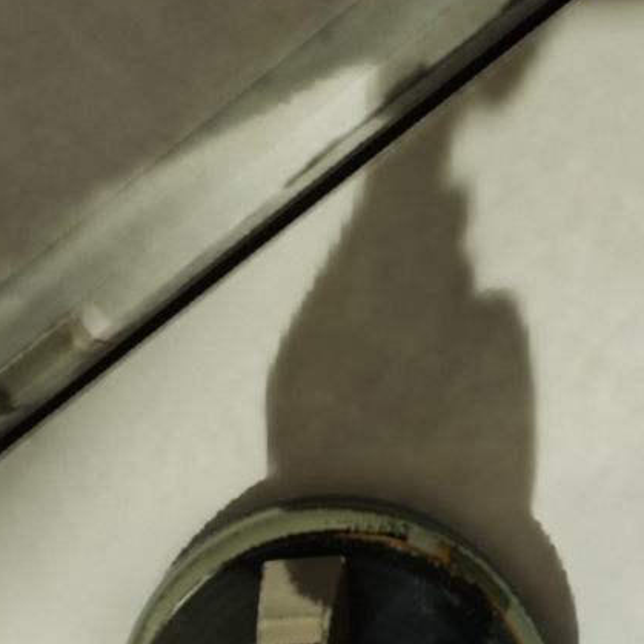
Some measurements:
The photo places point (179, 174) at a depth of ten centimetres.
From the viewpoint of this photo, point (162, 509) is eleven centimetres away.
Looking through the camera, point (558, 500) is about eleven centimetres away.
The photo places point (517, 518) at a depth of eleven centimetres.
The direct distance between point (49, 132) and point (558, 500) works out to nine centimetres.
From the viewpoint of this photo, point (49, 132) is nine centimetres away.
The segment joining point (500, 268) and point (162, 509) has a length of six centimetres.
